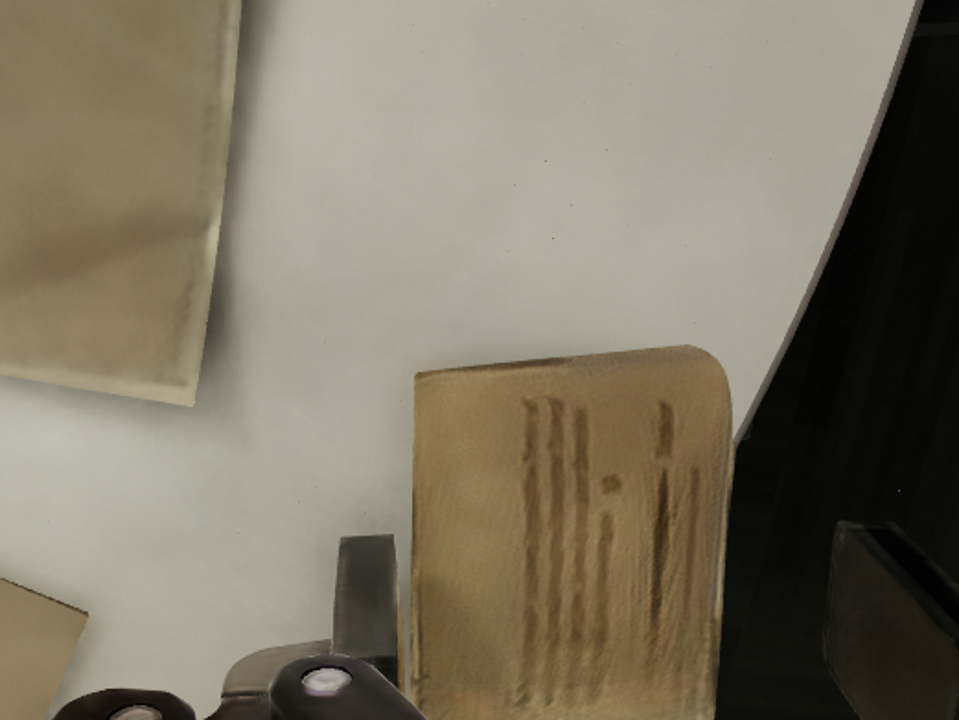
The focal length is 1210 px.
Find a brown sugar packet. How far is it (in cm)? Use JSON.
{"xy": [582, 466], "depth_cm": 17.2}
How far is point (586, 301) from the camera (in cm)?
16.8
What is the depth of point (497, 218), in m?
0.164
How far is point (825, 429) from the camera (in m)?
0.939
